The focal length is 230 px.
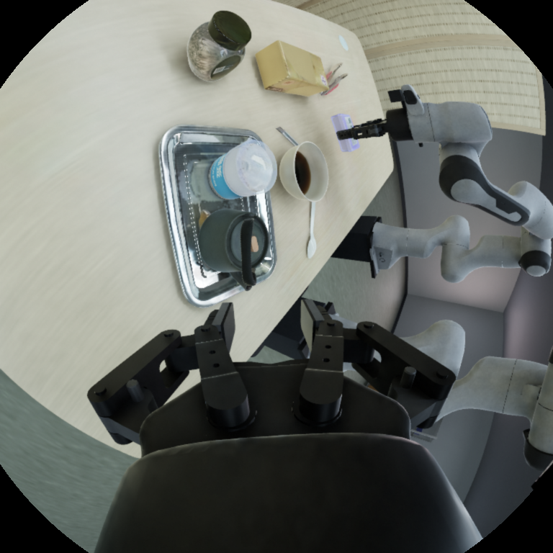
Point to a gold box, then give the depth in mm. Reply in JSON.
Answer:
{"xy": [282, 61], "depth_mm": 285}

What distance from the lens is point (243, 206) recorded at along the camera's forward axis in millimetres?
364

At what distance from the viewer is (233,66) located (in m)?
0.25

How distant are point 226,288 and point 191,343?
9.85 inches

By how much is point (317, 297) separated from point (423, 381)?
1.97 m

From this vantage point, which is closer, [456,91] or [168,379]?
[168,379]

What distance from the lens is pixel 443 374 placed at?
0.06 m

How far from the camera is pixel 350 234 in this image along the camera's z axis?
0.87m

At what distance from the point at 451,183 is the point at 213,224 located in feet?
1.39

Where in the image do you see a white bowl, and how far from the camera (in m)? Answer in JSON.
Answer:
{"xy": [304, 175], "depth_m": 0.442}

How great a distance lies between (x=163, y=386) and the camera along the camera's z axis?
0.284 ft

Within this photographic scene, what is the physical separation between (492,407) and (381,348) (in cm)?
44.4

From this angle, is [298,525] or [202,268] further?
[202,268]

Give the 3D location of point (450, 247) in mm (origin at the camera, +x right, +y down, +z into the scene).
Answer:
(610, -102, 644)

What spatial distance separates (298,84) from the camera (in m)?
0.34

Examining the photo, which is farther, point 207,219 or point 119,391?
point 207,219

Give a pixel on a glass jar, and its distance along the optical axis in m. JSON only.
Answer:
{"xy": [199, 57], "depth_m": 0.195}

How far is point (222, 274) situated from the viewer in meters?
0.36

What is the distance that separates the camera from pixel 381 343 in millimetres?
91

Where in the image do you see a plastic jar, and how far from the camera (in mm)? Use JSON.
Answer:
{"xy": [219, 181], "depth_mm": 288}

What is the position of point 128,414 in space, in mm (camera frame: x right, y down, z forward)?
(-52, 48, 58)

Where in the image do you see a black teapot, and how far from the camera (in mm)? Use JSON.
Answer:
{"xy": [209, 248], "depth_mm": 299}
